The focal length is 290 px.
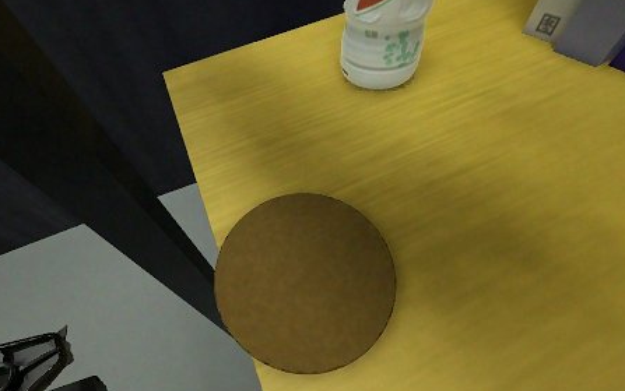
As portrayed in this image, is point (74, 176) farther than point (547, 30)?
No

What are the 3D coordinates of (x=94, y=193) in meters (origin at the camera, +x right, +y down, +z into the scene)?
(-0.190, -0.001, 0.225)

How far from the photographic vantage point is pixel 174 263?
361 millimetres

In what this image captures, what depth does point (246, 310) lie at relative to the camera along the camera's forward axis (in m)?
0.150

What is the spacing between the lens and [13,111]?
15.3cm

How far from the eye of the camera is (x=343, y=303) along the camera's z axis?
0.503ft

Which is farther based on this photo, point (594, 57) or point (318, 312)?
point (594, 57)

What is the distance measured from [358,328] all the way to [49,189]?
0.806ft

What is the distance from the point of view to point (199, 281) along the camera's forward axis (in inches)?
16.90

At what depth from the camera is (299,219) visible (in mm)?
180

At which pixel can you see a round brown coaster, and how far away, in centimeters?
(320,286), 15.8 centimeters

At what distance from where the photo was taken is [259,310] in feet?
0.493

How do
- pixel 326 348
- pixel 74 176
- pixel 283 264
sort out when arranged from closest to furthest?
1. pixel 326 348
2. pixel 283 264
3. pixel 74 176

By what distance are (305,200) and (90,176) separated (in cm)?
17.8

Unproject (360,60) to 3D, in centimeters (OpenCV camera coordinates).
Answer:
(3.5, -11.0, 23.4)

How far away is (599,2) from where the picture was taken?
0.241 metres

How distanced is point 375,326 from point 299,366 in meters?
0.040
